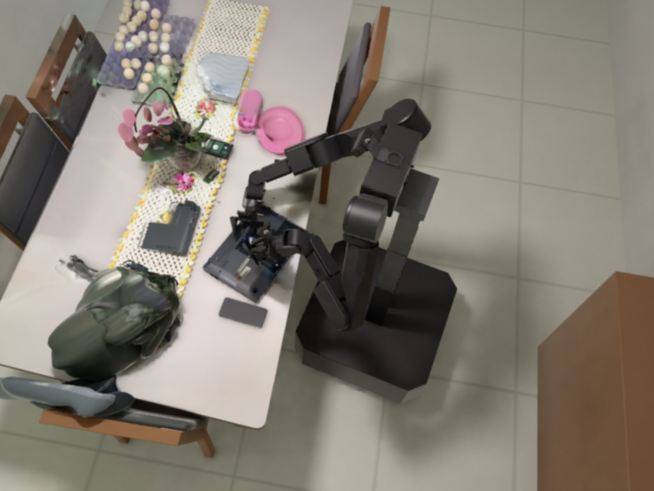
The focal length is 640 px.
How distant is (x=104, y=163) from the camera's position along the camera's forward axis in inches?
100.90

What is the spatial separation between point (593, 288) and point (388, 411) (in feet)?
4.128

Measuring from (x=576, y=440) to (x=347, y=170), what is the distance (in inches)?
70.26

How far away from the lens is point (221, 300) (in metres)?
2.314

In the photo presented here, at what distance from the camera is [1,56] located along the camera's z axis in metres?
2.995

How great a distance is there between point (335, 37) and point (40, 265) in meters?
1.638

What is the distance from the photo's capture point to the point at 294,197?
2.545 meters

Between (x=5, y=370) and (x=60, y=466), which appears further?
(x=5, y=370)

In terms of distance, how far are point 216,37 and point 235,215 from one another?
0.953 m

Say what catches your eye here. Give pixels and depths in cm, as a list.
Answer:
- jacket [56,394]: 189.4 cm
- dark green backpack [131,328]: 202.3 cm

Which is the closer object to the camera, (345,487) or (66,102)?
(66,102)

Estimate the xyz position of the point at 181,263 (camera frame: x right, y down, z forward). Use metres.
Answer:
(-0.540, 0.067, 2.370)

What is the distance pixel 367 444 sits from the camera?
2862 millimetres

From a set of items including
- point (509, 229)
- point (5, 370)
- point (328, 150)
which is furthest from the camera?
point (509, 229)

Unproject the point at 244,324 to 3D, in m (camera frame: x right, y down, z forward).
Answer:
(-0.294, 0.279, 2.277)

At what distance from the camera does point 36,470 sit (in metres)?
2.712

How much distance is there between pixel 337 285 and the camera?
210.8cm

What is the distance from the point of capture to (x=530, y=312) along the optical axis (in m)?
3.225
